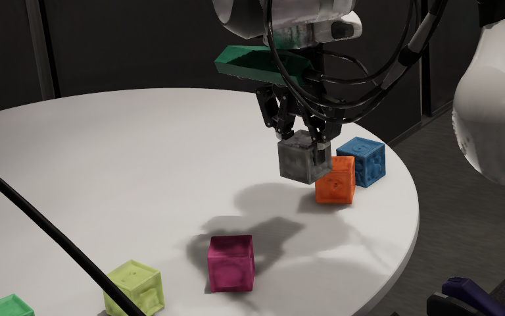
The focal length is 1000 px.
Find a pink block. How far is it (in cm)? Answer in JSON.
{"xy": [232, 272], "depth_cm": 127.0}
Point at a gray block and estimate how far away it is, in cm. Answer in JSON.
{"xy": [300, 147], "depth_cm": 138.2}
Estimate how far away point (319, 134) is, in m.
1.363
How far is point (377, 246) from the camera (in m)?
1.356
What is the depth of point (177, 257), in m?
1.374
